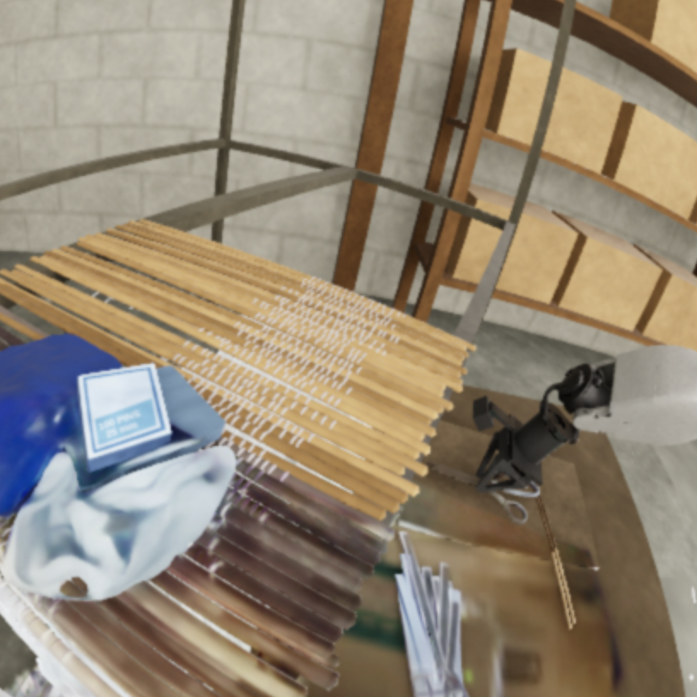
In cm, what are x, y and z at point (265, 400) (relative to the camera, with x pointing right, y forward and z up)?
(-5.9, 32.6, -3.7)

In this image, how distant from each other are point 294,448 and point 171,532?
10.8 cm

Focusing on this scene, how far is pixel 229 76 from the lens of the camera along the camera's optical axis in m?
1.161

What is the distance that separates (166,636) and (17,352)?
0.804 ft

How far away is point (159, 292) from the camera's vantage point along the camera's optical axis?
42.4cm

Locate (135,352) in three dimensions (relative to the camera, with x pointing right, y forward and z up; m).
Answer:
(-0.167, 0.338, -0.001)

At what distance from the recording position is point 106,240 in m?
0.509

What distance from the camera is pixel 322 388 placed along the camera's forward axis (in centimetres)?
35.4

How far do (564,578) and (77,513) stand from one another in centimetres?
66.7

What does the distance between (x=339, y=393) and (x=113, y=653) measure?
241mm

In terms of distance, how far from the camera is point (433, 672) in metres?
0.441

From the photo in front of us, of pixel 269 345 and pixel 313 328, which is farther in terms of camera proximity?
pixel 313 328

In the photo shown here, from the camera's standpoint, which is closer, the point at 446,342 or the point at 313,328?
the point at 313,328

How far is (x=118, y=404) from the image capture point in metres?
0.253

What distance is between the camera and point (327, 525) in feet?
0.822

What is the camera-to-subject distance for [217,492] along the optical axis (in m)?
0.244

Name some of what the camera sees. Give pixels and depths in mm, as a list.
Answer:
- pale crumpled cloth [128,511]: 210 mm
- thin long sticks [315,424]: 318 mm
- paper strips [422,641]: 469 mm
- dark grey rack [178,216]: 623 mm

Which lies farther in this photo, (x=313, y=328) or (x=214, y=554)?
(x=313, y=328)
